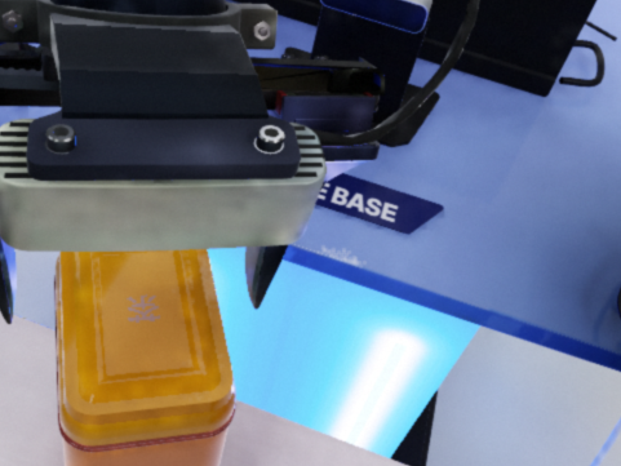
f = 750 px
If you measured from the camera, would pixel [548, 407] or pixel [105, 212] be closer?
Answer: Between pixel [548, 407] and pixel [105, 212], the one that comes first in depth is pixel [105, 212].
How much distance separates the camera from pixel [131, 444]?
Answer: From the viewpoint of this photo, pixel [131, 444] is 254 mm away.
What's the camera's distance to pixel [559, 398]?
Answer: The picture puts pixel [559, 398] at a depth of 1393 mm.
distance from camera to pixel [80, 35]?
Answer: Pixel [80, 35] is at a depth of 192 mm.
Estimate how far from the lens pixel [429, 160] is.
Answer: The distance from the camera to pixel [429, 160] comes out to 582 mm.
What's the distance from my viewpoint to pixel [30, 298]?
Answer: Judging by eye, pixel [30, 298] is 1314 mm from the camera.
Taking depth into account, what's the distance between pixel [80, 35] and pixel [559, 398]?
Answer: From pixel [80, 35] to pixel [559, 398] it is 1354 mm.
